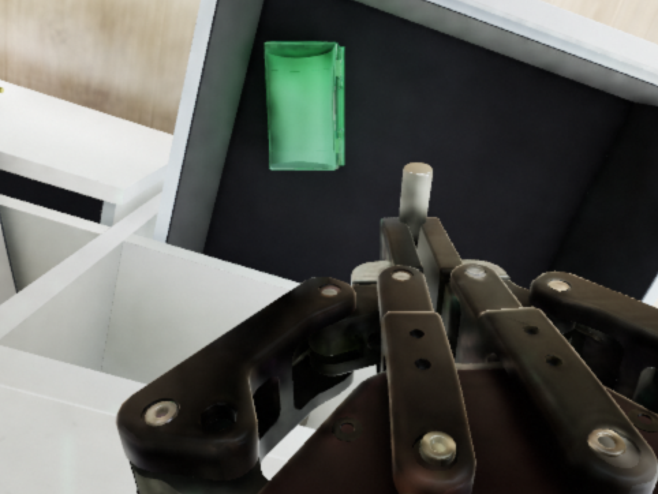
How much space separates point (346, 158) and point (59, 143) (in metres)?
0.325

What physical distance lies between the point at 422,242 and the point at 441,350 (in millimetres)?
69

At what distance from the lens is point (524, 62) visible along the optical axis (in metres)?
0.607

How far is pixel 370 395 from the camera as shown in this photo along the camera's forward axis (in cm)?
9.0

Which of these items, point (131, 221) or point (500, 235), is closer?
point (131, 221)

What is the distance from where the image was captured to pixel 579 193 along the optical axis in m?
0.662

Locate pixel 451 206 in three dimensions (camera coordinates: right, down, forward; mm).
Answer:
(164, -54, 677)

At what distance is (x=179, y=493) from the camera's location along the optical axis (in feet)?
0.264

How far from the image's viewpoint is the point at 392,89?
629mm

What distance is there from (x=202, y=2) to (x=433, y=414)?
1.416 feet

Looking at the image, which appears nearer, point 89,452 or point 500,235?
point 89,452

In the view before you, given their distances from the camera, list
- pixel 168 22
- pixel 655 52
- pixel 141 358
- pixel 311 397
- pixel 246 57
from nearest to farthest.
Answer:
pixel 311 397 < pixel 655 52 < pixel 141 358 < pixel 246 57 < pixel 168 22

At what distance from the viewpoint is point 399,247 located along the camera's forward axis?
0.473 feet

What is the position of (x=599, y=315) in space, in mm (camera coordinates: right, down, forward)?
(59, 15, 109)

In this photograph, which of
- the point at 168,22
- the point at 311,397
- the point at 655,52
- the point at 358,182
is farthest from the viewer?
the point at 168,22

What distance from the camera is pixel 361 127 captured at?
25.45 inches

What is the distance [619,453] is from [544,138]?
0.638m

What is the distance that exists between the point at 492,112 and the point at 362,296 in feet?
1.877

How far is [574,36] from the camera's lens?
40.2 cm

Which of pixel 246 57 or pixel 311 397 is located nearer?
pixel 311 397

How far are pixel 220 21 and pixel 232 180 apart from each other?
10.09 inches

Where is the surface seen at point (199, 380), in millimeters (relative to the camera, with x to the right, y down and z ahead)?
(-23, 24, 91)

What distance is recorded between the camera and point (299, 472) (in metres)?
0.076
